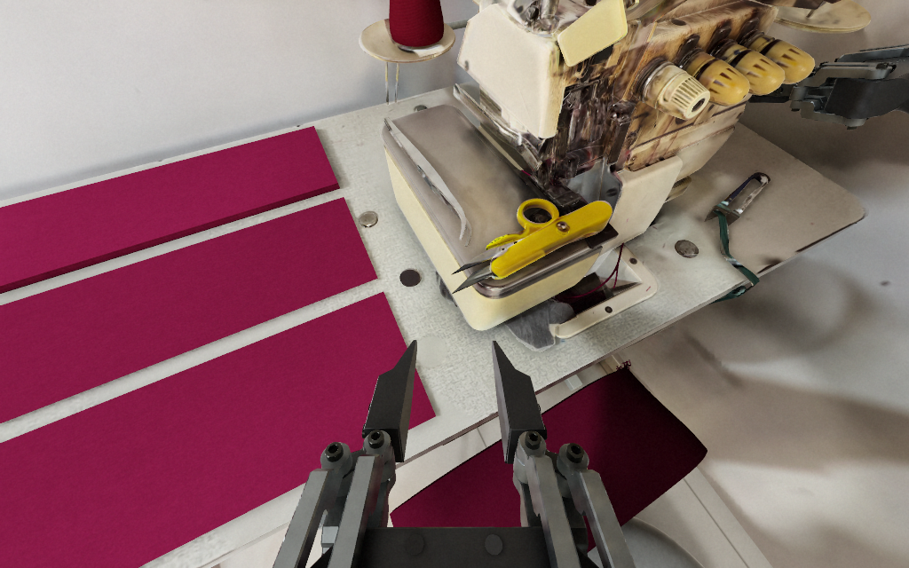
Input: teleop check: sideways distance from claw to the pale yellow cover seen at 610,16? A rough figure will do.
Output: right: 6 centimetres
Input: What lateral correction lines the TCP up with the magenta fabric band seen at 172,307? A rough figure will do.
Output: left: 25 centimetres
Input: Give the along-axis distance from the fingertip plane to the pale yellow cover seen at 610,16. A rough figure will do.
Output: about 3 centimetres
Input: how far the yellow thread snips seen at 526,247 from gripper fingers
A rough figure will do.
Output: about 8 centimetres
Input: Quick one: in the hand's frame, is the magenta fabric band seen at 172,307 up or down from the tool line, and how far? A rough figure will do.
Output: down: 5 centimetres
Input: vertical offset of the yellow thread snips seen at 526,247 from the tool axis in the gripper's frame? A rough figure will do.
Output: up: 3 centimetres
